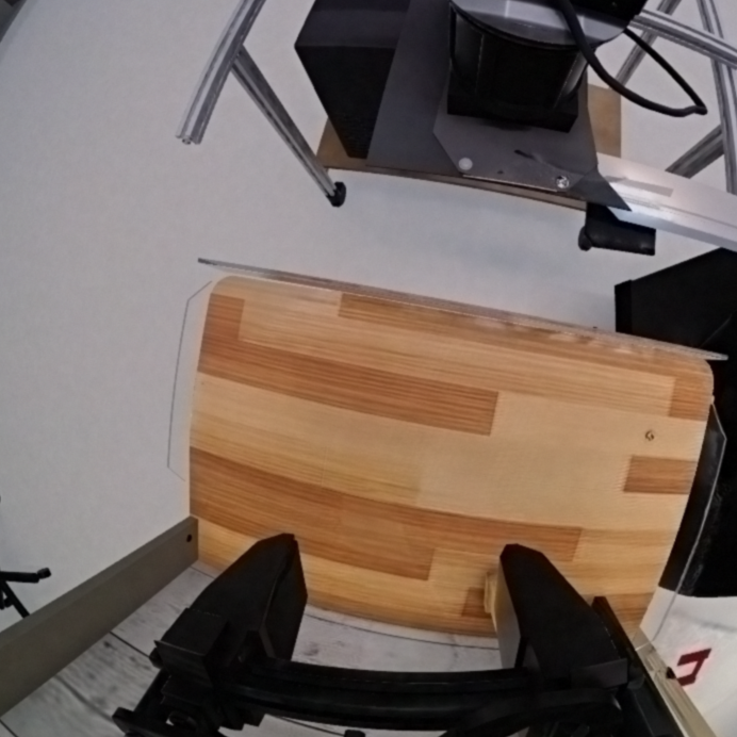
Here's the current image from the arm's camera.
Need depth of the spot at (210, 415) from the camera. In meters, please. -> Estimated at 0.299 meters.
How far does the camera sit from the spot at (406, 495), in meters? -> It's about 0.274 meters away.
The spot at (362, 402) — depth, in meters? -> It's about 0.276 meters away.
